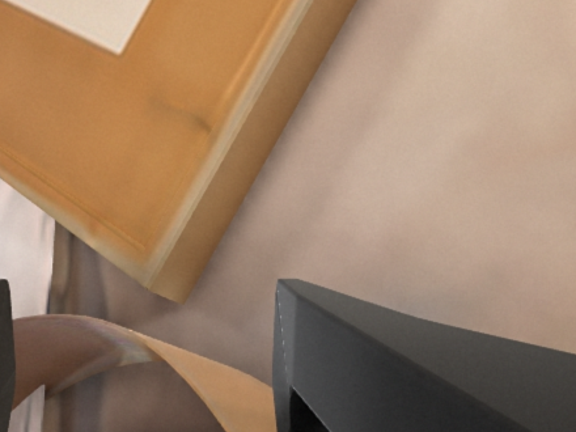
Depth of point column 170, row 12 from the viewer? Answer: Point column 170, row 12 sits about 22.2 centimeters away.
Depth of point column 274, row 138 from the viewer? Answer: Point column 274, row 138 sits about 21.2 centimeters away.
Depth of point column 200, row 128 from the viewer? Answer: Point column 200, row 128 sits about 20.8 centimeters away.
Depth of point column 89, row 338 from the viewer? Answer: Point column 89, row 338 sits about 19.1 centimeters away.
Depth of point column 431, row 359 from the viewer? Answer: Point column 431, row 359 sits about 5.2 centimeters away.
